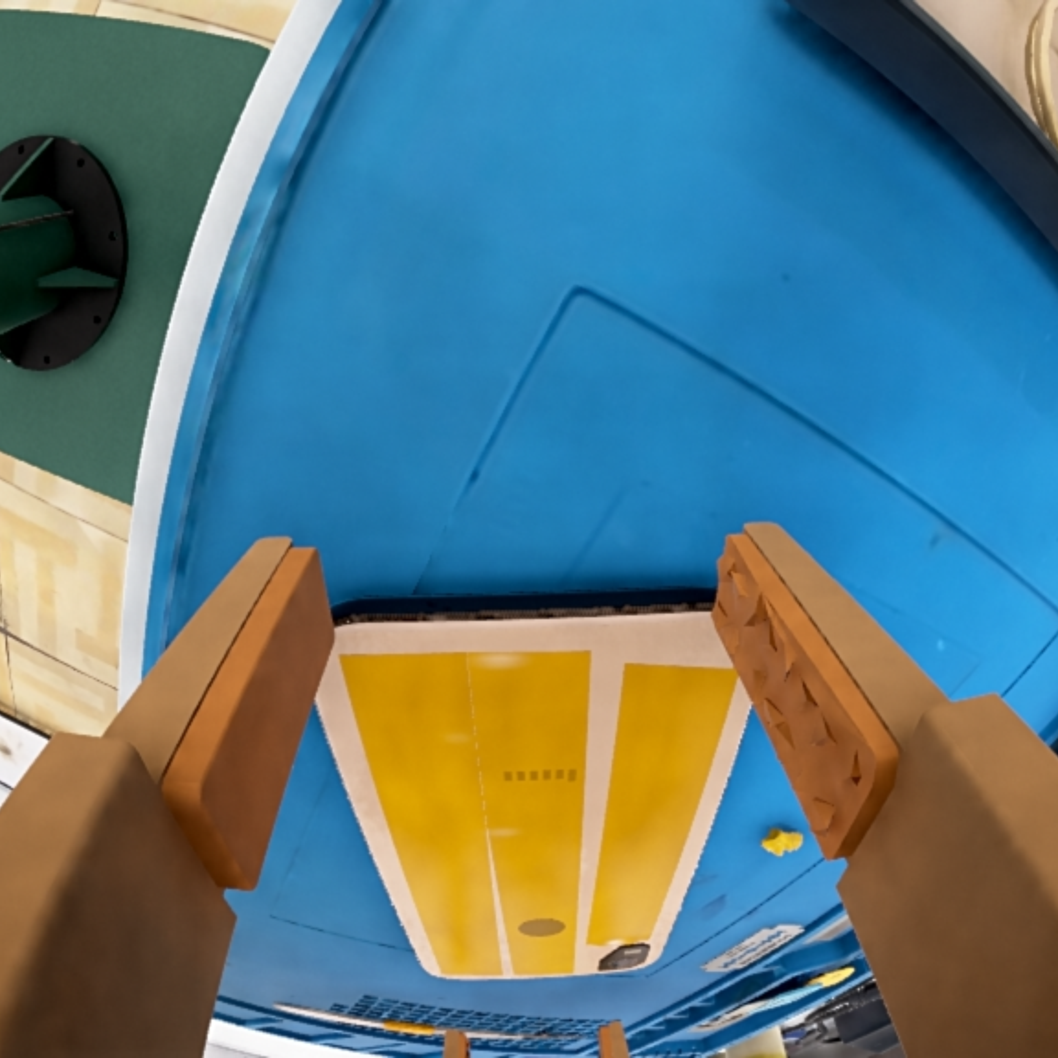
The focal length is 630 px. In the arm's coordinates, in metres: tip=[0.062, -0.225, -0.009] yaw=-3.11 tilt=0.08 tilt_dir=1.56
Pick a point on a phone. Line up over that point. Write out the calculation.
Phone: at (520, 763)
Where the gripper would land: (516, 488)
Error right in the image ≈ -0.001 m
Error up in the image ≈ -0.050 m
Image right, in the arm's axes = (cos(yaw), sin(yaw)) = (cos(-3.11), sin(-3.11)) = (-1.000, -0.032)
Image up, in the arm's axes = (-sin(yaw), cos(yaw)) = (0.032, -1.000)
Move = error right × image right + error up × image up = -0.001 × (-1.000, -0.032) + (-0.050) × (0.032, -1.000) = (-0.001, 0.050) m
Goal = tip + move = (0.062, -0.225) + (-0.001, 0.050) = (0.061, -0.175) m
Distance to move = √((-0.001)² + 0.050²) = 0.050 m
Lined up to begin with (within 0.02 m)? 0.050 ≥ 0.02, so no
